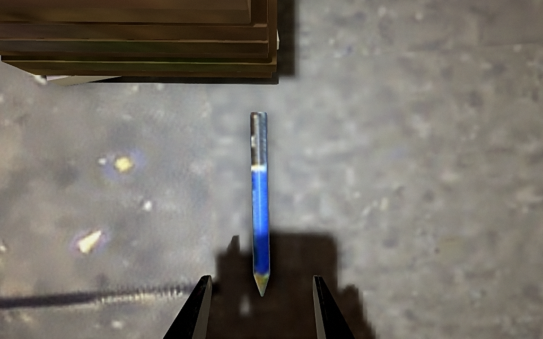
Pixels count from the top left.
<question>Test item: indicate whether the spot at (534, 336) is located left or right of the gripper.</question>
<answer>right</answer>
<question>tcp to the blue pencil along the approach axis, how far
Measure in cm.</question>
<answer>5.6</answer>
<question>Relative to where the hand is now, is the spot at (324, 220) left or right?</question>
<answer>right</answer>
<question>How far is the blue pencil laterally from where the fingertips are? Measure in cm. Count right as positive.</question>
<answer>-0.3</answer>
<question>sideways + vertical offset from gripper axis to the spot at (25, 36)
Measure in cm. Count right and up as positive.</question>
<answer>-7.9, +6.8</answer>
<question>For the gripper to line up with the spot at (534, 336), what vertical move in the gripper's own frame is needed? Measure in cm. Use signs: + is up.</question>
<answer>-7.6</answer>
